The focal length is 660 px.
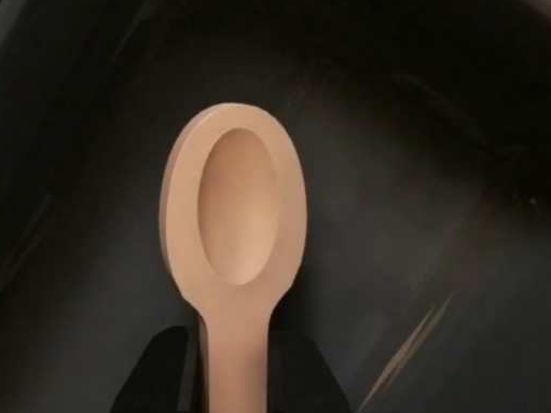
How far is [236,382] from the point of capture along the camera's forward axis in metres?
0.16

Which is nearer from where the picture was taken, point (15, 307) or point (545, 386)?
point (545, 386)

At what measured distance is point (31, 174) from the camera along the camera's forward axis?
0.618ft

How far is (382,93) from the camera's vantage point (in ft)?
0.65

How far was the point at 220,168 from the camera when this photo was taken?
0.512ft

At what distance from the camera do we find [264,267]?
0.530 ft

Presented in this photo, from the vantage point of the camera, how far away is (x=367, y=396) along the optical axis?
0.22 metres

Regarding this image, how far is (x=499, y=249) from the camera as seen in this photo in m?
0.21

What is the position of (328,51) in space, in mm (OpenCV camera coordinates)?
(15, -45, 192)

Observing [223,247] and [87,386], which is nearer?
[223,247]

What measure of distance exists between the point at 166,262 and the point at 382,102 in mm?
84

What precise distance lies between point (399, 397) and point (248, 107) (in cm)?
11.6

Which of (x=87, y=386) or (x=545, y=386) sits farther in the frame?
(x=87, y=386)

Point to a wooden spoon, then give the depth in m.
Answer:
(226, 194), 0.159 m

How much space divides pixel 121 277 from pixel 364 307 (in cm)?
7.8

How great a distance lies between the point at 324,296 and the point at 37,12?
0.12 m

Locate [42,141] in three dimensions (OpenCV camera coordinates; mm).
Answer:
(-66, -18, 184)

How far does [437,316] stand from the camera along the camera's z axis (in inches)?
8.46
